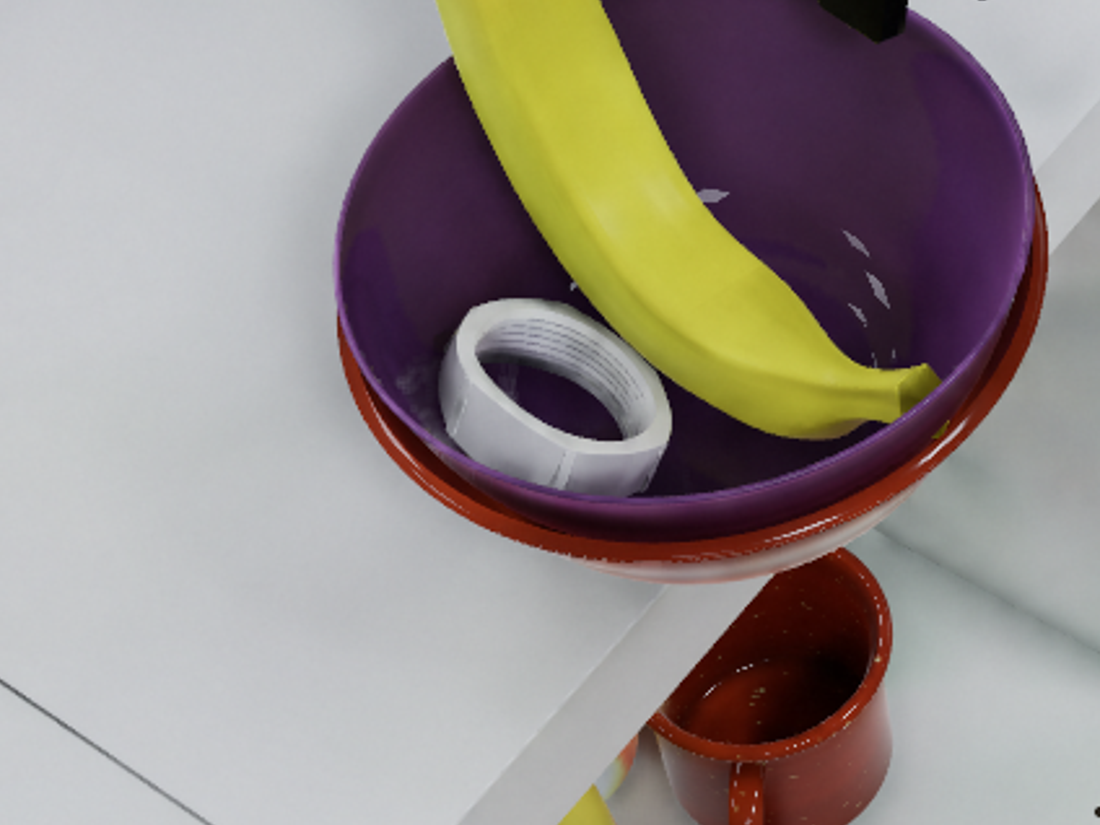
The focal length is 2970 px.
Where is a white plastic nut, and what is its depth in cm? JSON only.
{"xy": [489, 429], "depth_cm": 65.7}
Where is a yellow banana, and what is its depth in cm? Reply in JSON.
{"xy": [548, 73], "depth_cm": 66.7}
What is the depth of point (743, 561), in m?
0.629
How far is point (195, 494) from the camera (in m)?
0.707
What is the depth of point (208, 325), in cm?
74.0
